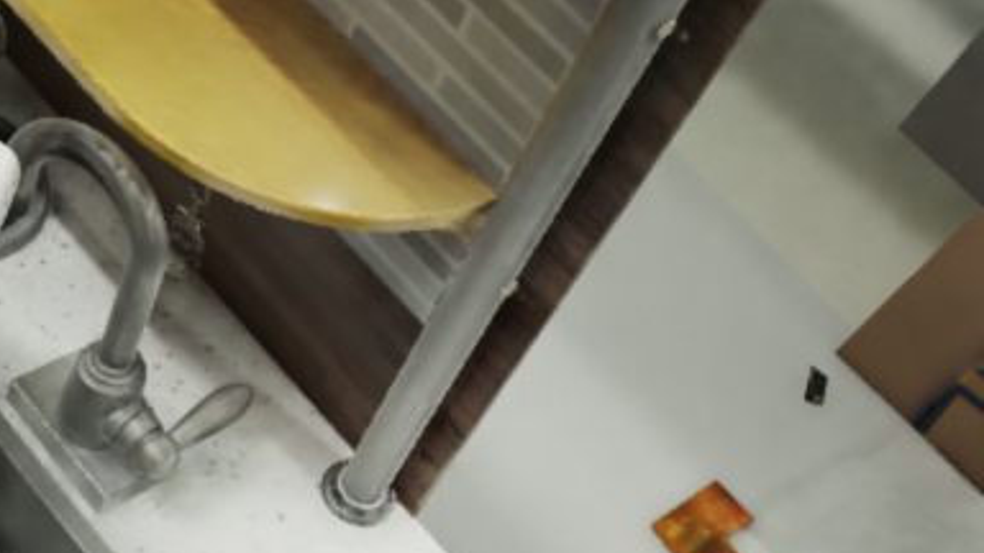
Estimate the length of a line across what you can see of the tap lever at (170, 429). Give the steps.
True size ≈ 6.9 cm
Edges: (132, 460), (229, 384)
Size in pixels = √((229 - 132)² + (460 - 384)²) = 123 px
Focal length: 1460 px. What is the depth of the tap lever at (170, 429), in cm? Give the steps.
Distance = focal length × true size / size in pixels = 1460 × 6.9 / 123 = 81.9 cm
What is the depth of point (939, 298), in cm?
180.7
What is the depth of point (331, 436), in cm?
88.0
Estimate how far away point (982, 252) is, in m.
1.738
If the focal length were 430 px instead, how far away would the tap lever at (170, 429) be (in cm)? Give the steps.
Distance = focal length × true size / size in pixels = 430 × 6.9 / 123 = 24.1 cm
